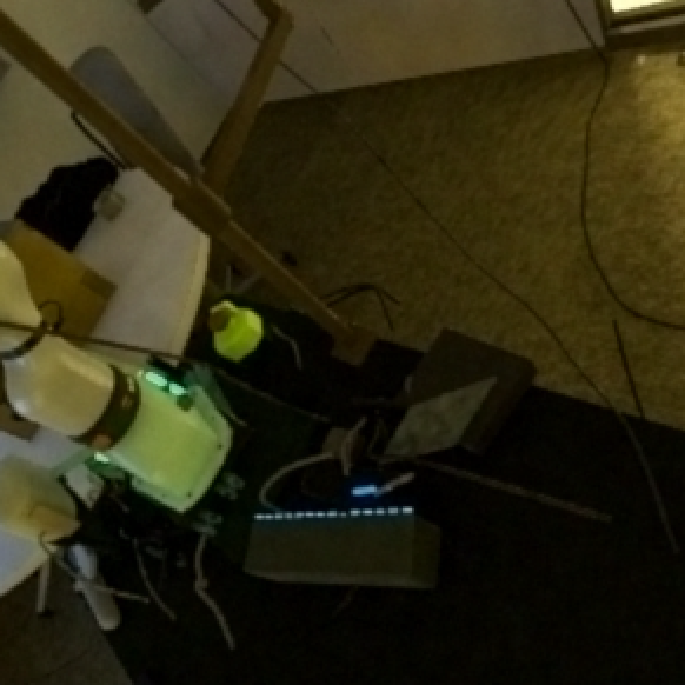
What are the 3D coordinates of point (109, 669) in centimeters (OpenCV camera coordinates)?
(-83.8, 119.9, 178.5)

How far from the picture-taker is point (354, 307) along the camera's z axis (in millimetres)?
2013

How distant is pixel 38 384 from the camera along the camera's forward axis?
67.4cm

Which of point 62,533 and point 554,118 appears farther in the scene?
point 554,118

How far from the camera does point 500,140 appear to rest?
201.2cm

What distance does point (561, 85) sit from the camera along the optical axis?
6.462ft

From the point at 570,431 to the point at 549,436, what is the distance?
21 mm

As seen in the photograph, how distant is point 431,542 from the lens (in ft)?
1.79

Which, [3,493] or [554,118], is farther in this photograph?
[554,118]

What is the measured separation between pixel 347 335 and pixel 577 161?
131.1 cm

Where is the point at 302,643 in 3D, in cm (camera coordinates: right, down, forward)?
(-4.8, 36.5, 59.3)

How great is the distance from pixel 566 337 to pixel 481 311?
0.28 m

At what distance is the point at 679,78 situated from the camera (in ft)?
5.54

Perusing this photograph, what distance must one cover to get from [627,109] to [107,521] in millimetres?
1797

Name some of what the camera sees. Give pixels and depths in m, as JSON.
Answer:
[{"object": "long grey box", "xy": [295, 540], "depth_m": 0.601}, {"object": "dark flat box", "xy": [469, 398], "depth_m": 0.604}]

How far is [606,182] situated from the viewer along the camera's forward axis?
164.5 cm

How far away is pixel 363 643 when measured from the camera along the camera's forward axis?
551 millimetres
